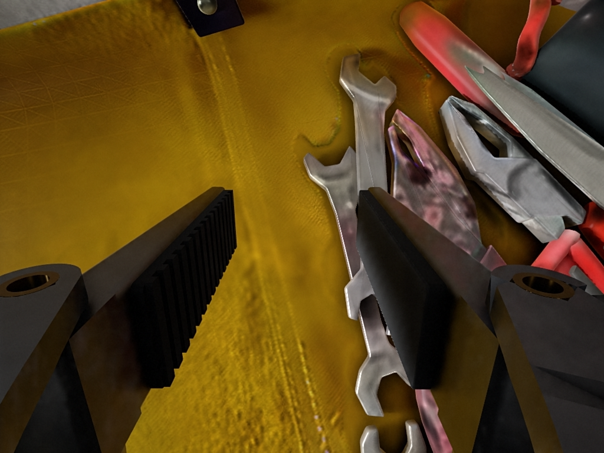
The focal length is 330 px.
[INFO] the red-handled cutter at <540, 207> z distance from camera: 0.15 meters
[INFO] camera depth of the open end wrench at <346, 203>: 0.16 meters
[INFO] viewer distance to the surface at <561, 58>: 0.14 meters
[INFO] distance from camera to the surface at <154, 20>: 0.16 meters
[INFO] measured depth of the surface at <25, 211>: 0.16 meters
